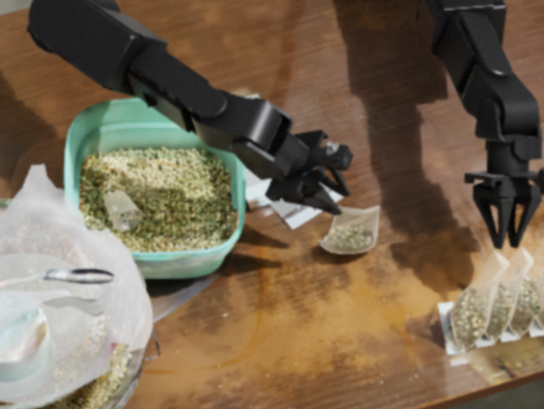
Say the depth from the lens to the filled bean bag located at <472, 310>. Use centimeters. About 348cm
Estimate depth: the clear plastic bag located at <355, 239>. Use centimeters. About 354cm
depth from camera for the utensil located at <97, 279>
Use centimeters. About 324cm
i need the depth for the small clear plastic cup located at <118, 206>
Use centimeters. About 354cm
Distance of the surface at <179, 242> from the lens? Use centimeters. About 354cm
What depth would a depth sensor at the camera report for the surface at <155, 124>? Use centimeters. About 363cm
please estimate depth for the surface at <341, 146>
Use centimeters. About 336cm
